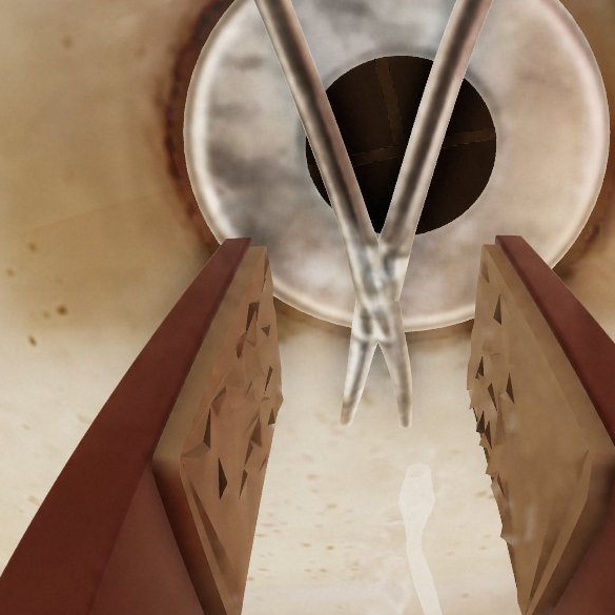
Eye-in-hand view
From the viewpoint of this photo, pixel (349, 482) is 10 cm away.
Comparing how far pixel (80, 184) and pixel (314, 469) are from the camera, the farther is pixel (314, 469).
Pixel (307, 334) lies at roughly 8 cm from the camera.
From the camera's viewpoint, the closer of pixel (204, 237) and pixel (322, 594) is pixel (204, 237).
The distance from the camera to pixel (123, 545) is 3 cm.
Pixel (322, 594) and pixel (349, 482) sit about 5 cm from each other.
